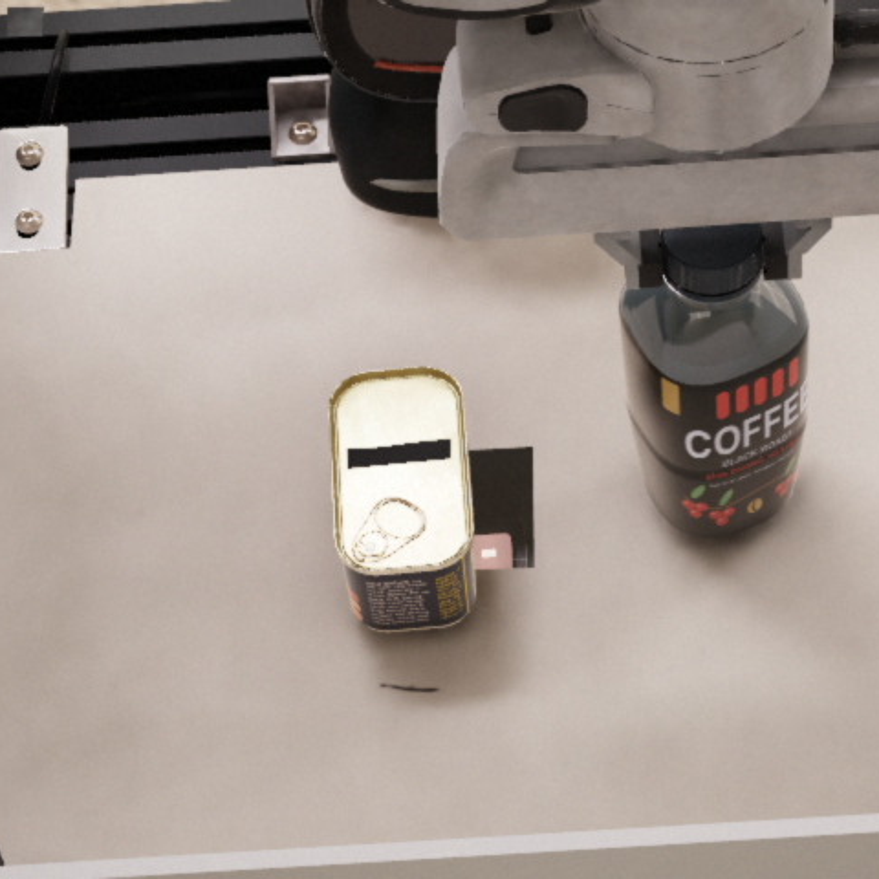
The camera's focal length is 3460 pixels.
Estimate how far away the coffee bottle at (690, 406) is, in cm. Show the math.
Real size: about 7.3 cm
Edges: (626, 410), (807, 400)
Size in the image = sqrt((807 - 626)^2 + (410 - 400)^2) = 181 px
Distance from the camera = focal length * real size / size in the image = 3460 * 7.3 / 181 = 139.5 cm
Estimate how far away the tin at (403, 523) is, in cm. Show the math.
Real size: about 10.9 cm
Edges: (395, 368), (409, 629)
Size in the image = sqrt((409 - 395)^2 + (629 - 368)^2) = 261 px
Distance from the camera = focal length * real size / size in the image = 3460 * 10.9 / 261 = 144.5 cm
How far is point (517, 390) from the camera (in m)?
1.474
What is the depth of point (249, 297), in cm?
151.2
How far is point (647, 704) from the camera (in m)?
1.379
